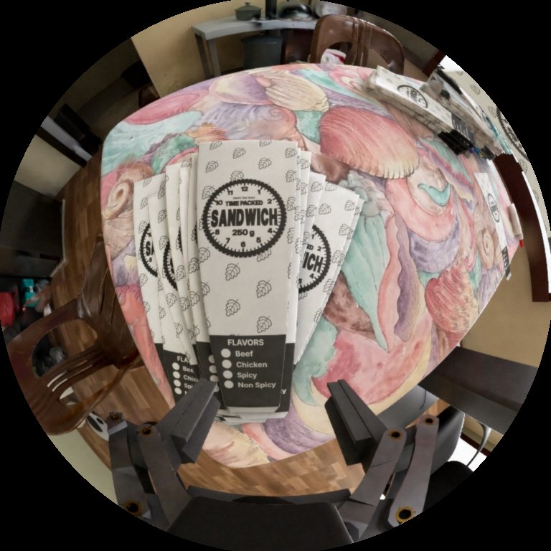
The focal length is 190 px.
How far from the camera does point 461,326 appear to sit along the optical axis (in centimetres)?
22.0

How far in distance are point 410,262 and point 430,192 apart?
140 millimetres

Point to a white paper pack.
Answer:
(262,225)

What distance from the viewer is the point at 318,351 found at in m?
0.198

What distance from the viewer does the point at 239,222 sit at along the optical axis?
172 millimetres

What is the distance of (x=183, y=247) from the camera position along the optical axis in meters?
0.177

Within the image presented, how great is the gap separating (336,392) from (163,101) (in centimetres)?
48.1

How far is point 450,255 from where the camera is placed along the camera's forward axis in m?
0.220

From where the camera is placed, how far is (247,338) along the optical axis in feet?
0.547

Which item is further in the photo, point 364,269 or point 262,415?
point 364,269

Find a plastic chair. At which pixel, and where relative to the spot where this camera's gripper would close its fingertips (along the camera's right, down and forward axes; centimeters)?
(97, 320), offset (-57.2, 6.3, 29.7)

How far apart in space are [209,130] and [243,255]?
0.662 ft

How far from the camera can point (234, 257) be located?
0.170 m

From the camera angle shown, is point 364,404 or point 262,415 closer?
point 364,404

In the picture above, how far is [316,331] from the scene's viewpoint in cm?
19.9

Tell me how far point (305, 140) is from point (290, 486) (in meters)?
2.014

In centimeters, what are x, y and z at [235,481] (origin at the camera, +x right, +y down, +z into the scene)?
(-31.6, 163.5, 86.2)

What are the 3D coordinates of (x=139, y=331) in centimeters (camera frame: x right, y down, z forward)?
(-16.3, 6.7, 18.4)

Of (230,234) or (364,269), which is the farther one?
(364,269)
